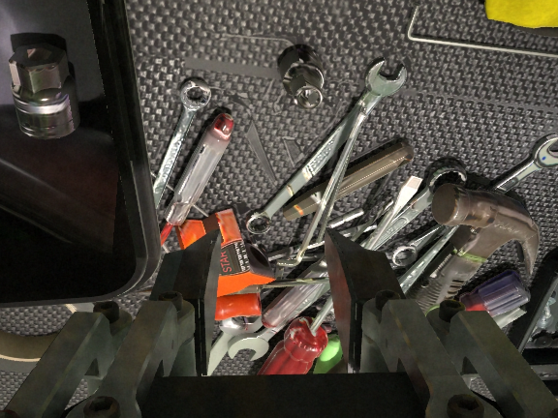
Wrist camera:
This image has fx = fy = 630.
Input: Range to the brown cold chisel located at 405,151? Measure in cm.
Output: The brown cold chisel located at 405,151 sits about 37 cm away.
Input: What depth would a depth sensor at the camera report for the large chrome socket located at 41,72? Measure in cm.
Output: Close to 29 cm.
Input: Given the spot at pixel 549,309 and the clear handled screwdriver located at 187,186, return the one closer to the camera.
Output: Closer: the clear handled screwdriver located at 187,186
Input: Give me the depth of the combination wrench located at 372,84. Measure in cm.
Output: 34 cm.
Input: Tell me the distance from the viewpoint to the stubby screwdriver located at 495,302. Measure in cm.
Output: It's 45 cm away.
